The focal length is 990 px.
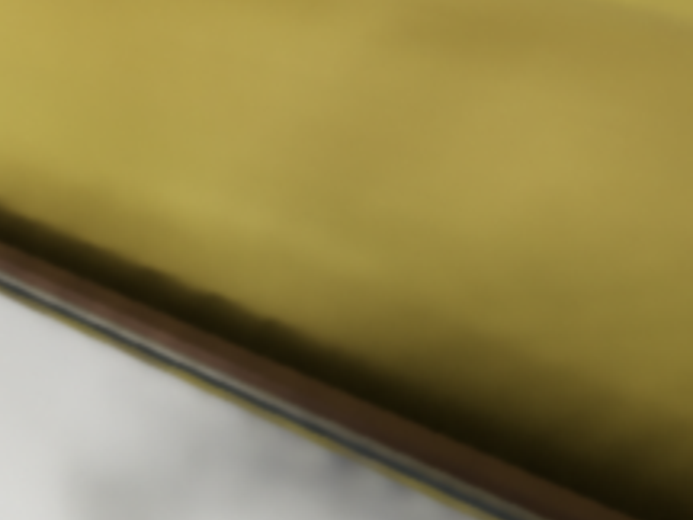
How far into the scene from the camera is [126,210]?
0.394 ft

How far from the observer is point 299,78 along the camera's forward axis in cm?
10.0

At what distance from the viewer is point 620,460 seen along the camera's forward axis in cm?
10.0

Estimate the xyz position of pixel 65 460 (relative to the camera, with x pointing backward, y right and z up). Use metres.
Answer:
(-0.119, -0.035, -0.025)

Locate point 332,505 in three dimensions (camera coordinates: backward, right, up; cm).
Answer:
(-9.8, -0.2, -2.4)

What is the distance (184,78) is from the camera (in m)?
0.107

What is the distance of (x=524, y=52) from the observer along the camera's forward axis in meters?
0.088

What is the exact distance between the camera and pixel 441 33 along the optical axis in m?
0.091

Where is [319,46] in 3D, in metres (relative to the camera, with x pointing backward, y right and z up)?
(-0.098, -0.003, 0.021)

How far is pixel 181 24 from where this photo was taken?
0.105 m

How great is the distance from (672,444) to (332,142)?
1.68 inches

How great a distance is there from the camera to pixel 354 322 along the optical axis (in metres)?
0.109

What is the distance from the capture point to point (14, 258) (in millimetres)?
121
